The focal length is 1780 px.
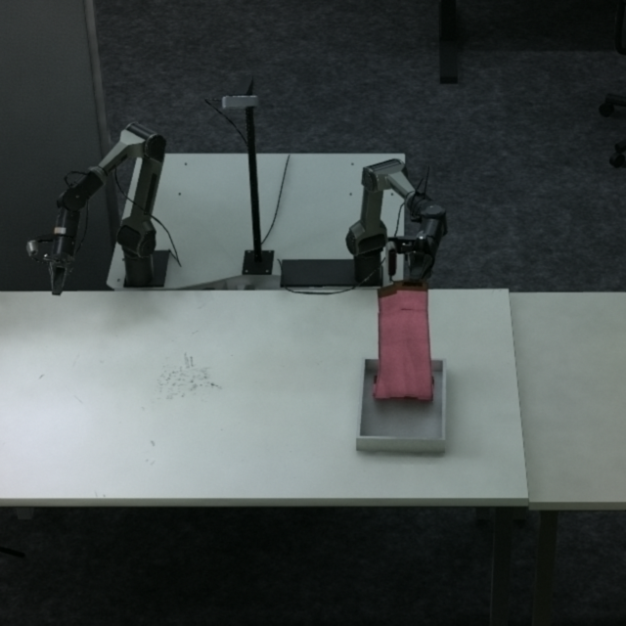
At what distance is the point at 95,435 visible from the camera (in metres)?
4.18

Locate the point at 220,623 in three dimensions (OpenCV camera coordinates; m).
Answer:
(-0.245, 0.823, 4.704)

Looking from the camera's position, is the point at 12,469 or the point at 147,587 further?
the point at 147,587

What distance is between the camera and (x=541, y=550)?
4.09 metres

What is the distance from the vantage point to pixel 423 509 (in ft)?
16.52

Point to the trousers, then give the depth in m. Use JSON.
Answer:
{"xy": [402, 380], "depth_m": 4.137}

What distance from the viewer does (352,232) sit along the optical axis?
4530 millimetres

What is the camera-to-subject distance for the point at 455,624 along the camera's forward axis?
467.6cm

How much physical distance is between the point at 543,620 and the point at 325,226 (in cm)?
126.4

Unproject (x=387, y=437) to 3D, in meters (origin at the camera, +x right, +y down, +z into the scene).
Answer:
(0.172, 0.287, 4.079)

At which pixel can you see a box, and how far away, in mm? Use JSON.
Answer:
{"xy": [408, 417], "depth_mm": 4191}

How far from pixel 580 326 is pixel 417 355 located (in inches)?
23.25

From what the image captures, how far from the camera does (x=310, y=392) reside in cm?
428.2

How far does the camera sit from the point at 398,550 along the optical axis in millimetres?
4906

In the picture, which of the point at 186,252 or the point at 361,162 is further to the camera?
the point at 361,162

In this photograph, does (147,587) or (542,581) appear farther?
(147,587)

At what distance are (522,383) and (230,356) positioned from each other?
2.375ft

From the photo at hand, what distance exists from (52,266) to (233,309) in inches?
20.15

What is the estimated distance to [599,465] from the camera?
405.9 centimetres
